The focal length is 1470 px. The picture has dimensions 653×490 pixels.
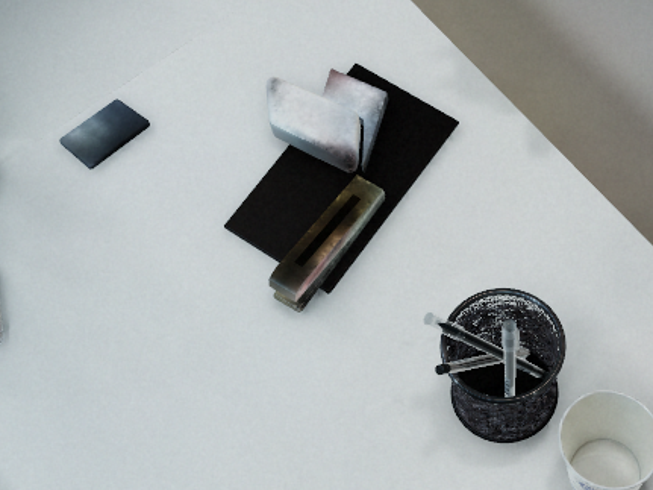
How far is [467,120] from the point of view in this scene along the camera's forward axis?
1246 millimetres

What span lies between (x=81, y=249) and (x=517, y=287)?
36.3 centimetres

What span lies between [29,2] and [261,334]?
15.93 inches

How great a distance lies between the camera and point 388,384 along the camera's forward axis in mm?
1147

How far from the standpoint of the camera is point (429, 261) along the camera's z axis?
1191mm

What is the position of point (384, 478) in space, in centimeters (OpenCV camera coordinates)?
(4.4, 17.7, 111.4)

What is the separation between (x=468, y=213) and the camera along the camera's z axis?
120.6 cm

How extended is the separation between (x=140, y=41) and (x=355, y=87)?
0.684ft

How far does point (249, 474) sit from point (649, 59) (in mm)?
1213

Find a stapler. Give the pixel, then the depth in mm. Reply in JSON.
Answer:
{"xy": [349, 217], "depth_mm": 1184}

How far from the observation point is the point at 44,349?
3.920 ft

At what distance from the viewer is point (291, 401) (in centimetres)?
115.0

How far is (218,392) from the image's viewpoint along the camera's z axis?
116.1cm

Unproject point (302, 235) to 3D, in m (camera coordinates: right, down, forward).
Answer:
(-0.020, -0.007, 1.208)

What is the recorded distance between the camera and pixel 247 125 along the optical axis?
1268 mm
